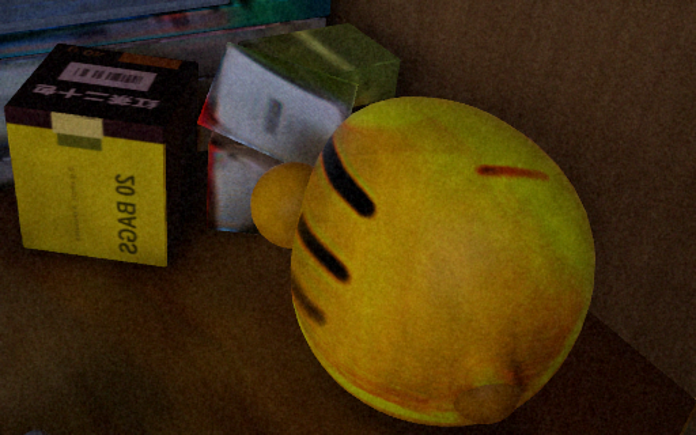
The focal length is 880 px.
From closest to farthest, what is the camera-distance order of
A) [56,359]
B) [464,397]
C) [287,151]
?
[464,397] < [56,359] < [287,151]

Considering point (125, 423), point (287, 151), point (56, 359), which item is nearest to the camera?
point (125, 423)

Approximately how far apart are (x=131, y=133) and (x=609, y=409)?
271 millimetres

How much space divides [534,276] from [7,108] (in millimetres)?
267

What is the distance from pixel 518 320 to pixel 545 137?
0.583 ft

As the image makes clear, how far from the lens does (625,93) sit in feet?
1.405

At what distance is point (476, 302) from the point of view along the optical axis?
32.6cm

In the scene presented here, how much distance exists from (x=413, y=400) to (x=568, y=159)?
179 mm

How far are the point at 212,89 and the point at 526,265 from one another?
0.216 metres

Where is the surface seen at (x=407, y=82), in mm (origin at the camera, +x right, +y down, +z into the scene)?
(39, -89, 575)

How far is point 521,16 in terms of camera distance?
1.556ft

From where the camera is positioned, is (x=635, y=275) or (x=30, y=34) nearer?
(x=635, y=275)

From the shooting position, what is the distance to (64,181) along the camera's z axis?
450mm

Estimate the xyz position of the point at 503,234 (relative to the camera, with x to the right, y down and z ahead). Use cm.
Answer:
(5.8, 0.6, 32.4)

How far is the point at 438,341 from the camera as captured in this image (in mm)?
335

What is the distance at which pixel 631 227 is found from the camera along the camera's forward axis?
44.7cm

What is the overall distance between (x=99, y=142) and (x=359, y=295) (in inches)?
6.69

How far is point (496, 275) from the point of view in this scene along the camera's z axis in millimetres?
324

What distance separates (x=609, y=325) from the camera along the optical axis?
0.477 metres

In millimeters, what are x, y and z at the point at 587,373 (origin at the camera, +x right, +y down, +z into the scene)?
(123, 80, 448)

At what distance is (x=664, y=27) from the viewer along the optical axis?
0.401m

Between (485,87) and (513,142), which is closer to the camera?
(513,142)

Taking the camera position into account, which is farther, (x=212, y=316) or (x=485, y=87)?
(x=485, y=87)
